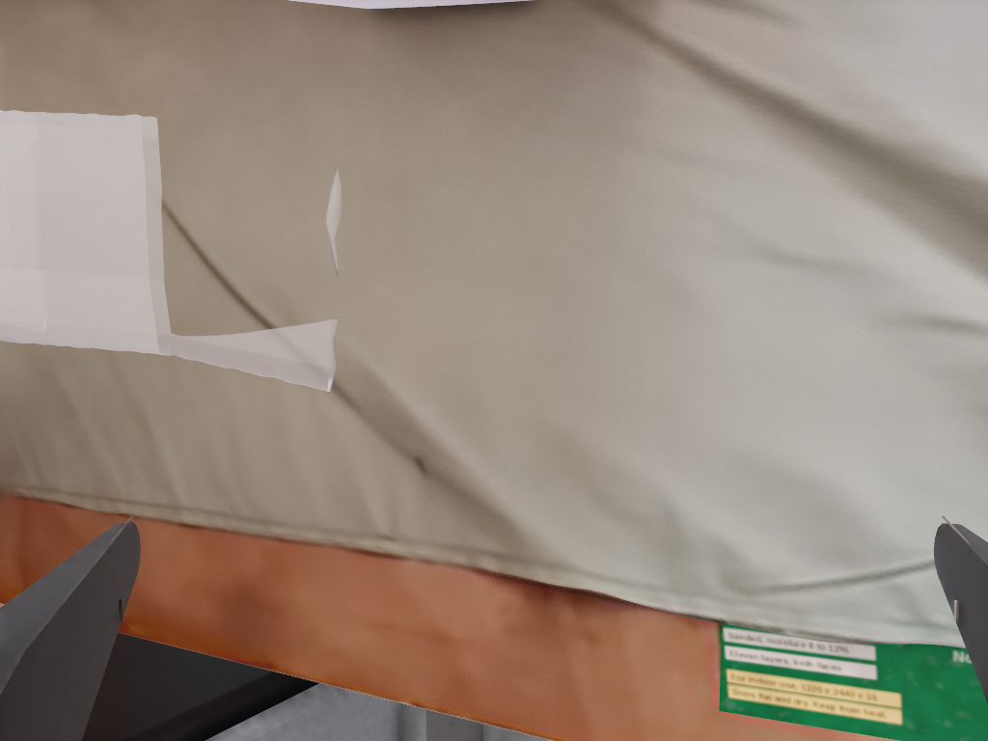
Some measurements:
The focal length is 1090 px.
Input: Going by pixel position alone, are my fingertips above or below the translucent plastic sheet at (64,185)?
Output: below
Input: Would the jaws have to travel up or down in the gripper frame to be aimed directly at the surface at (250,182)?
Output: down
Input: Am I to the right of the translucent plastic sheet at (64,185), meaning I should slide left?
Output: yes
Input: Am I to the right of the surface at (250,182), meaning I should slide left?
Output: yes
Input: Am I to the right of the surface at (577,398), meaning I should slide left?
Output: no
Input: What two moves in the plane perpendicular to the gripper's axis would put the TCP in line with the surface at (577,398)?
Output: right by 2.4 cm, down by 9.2 cm
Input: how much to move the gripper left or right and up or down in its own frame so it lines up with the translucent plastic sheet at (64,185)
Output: left by 18.9 cm, down by 5.1 cm
